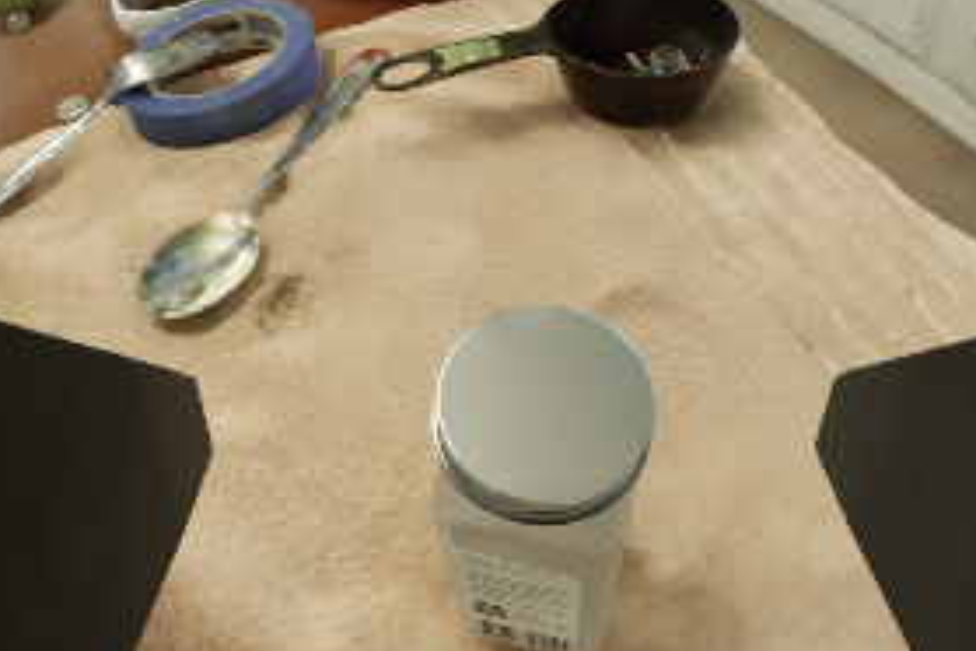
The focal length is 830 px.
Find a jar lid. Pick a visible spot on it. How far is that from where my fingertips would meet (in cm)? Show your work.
Where the fingertips would meet: pixel (519, 415), depth ≈ 9.3 cm
Jar lid: pixel (550, 407), depth ≈ 15.2 cm
Forward = object depth - fingertip depth = 15.2 - 9.3 = 5.9 cm
Right of the fingertips ≈ 0.8 cm
Down from the fingertips ≈ 0.9 cm
Distance = √(forward² + right² + down²) = √(5.9² + 0.8² + 0.9²) = 6.0 cm
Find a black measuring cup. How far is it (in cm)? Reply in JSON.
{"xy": [603, 43], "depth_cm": 40.2}
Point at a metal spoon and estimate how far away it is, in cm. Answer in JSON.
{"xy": [180, 50], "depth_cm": 39.4}
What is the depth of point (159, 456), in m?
0.078
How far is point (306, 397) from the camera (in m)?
0.281
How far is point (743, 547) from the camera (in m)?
0.236
